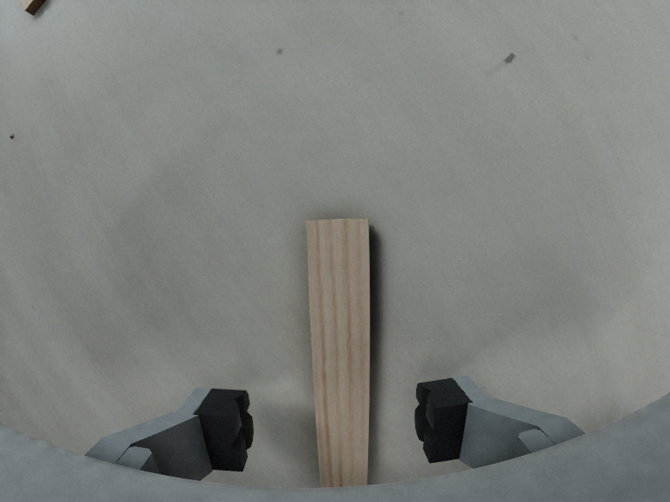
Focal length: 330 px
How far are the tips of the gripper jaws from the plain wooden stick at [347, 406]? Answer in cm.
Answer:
1.3cm.
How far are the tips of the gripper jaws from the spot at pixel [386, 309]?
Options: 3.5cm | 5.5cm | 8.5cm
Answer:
3.5cm
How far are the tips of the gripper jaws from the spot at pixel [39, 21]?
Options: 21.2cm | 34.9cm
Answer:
21.2cm
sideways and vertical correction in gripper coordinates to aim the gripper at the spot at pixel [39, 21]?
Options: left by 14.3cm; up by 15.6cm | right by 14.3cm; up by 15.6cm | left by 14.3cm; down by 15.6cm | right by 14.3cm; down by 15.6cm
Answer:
left by 14.3cm; up by 15.6cm
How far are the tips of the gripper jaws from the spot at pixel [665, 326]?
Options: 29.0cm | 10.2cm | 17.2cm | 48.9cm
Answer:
17.2cm
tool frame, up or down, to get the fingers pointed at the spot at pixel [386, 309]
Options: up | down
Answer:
up
